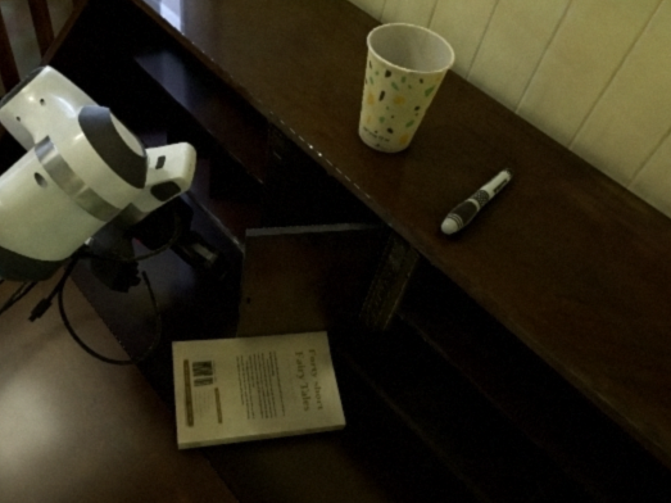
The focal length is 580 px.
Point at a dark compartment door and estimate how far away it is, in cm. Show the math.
Location: (303, 300)
Endpoints: (241, 280), (365, 280)
Size in pixels = 365 - 241 = 124 px
Actual size ≈ 14.9 cm
Depth = focal length * actual size / size in pixels = 580 * 14.9 / 124 = 69.7 cm
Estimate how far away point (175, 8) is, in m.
0.774
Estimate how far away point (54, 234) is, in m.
0.527
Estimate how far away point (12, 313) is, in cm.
76.3
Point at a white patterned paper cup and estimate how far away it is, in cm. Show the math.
Location: (395, 112)
Endpoints: (401, 149), (412, 24)
Size in pixels = sqrt((412 - 401)^2 + (149 - 24)^2) = 125 px
Actual size ≈ 12.9 cm
Depth = focal length * actual size / size in pixels = 580 * 12.9 / 125 = 59.9 cm
